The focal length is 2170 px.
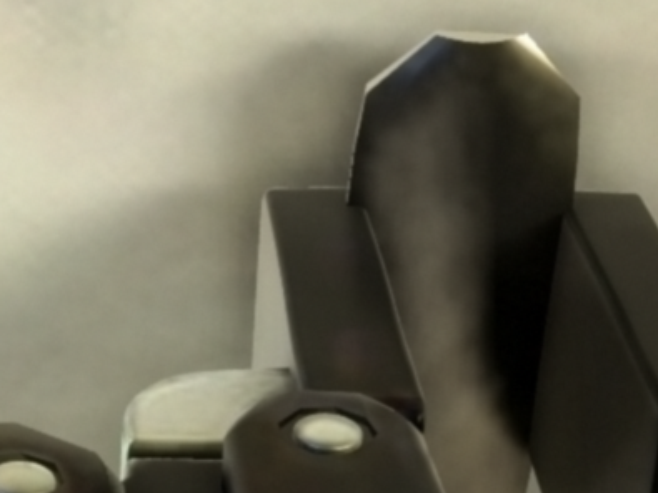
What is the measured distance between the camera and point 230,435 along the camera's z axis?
128 mm

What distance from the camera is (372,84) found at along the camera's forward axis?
6.39 inches

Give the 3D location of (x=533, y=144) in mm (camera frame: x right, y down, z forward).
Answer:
(15, -8, 164)

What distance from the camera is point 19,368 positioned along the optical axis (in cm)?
18.2

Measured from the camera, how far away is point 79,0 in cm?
16.9

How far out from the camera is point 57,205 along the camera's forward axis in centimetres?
17.6

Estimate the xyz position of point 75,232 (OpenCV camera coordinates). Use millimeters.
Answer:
(-21, -1, 177)

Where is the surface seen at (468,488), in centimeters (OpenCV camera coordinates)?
(1.1, 1.9, 17.6)

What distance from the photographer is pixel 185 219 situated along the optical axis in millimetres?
178

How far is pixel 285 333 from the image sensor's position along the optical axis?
0.492ft

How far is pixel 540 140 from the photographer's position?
0.164 m

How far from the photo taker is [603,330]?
0.509 ft
